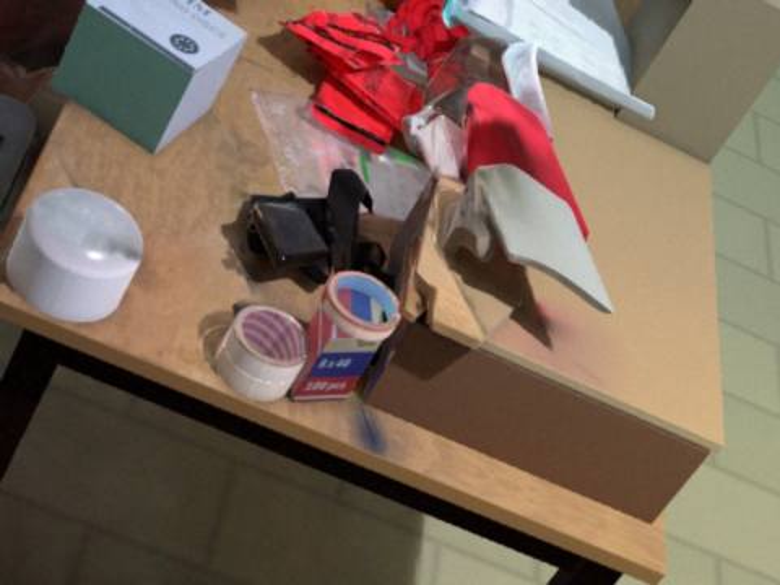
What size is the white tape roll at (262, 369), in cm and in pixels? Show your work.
Actual size ≈ 10.8 cm
Edges: (240, 393), (285, 312)
Apparent size = sqrt((285 - 240)^2 + (393 - 312)^2) = 93 px
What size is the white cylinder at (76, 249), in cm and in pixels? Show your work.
Actual size ≈ 14.4 cm
Edges: (45, 313), (103, 196)
Apparent size = sqrt((103 - 45)^2 + (313 - 196)^2) = 131 px
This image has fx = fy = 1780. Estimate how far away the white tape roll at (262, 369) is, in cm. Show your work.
Distance from the camera = focal length * actual size / apparent size = 1780 * 10.8 / 93 = 206.7 cm
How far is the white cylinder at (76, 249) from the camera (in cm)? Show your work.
Distance from the camera = focal length * actual size / apparent size = 1780 * 14.4 / 131 = 195.7 cm
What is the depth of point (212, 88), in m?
2.277
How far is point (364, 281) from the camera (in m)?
2.032
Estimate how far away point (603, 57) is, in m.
2.530
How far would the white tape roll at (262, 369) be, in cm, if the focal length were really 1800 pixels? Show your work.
Distance from the camera = focal length * actual size / apparent size = 1800 * 10.8 / 93 = 209.0 cm
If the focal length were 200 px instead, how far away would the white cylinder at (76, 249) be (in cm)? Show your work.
Distance from the camera = focal length * actual size / apparent size = 200 * 14.4 / 131 = 22.0 cm
